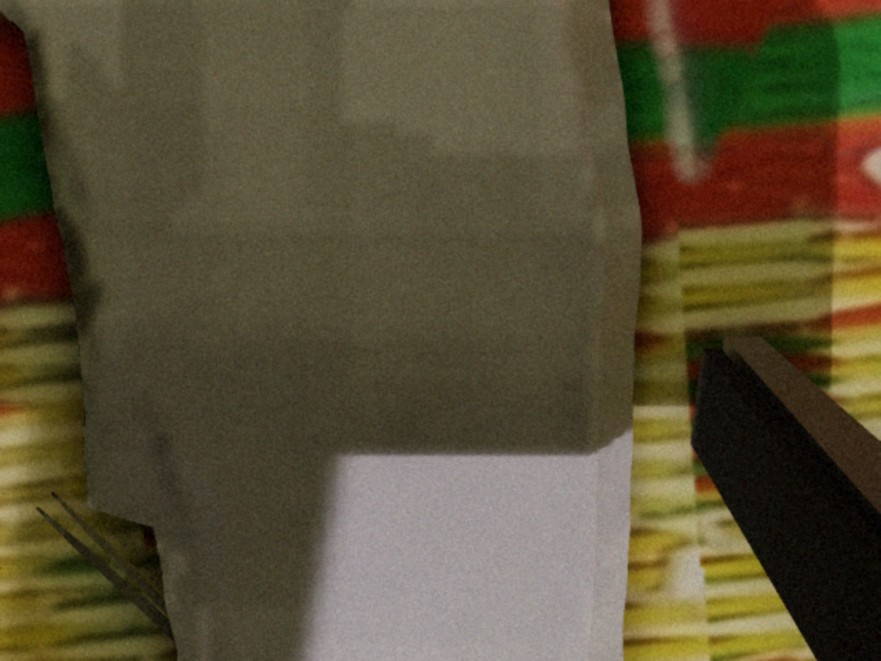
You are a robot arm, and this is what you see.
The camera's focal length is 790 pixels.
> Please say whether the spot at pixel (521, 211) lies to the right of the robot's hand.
Yes
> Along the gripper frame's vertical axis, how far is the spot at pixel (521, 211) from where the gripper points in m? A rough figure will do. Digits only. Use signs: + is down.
-0.02
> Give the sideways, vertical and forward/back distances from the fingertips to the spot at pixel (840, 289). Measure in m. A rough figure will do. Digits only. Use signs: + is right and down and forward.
[0.06, -0.01, 0.02]
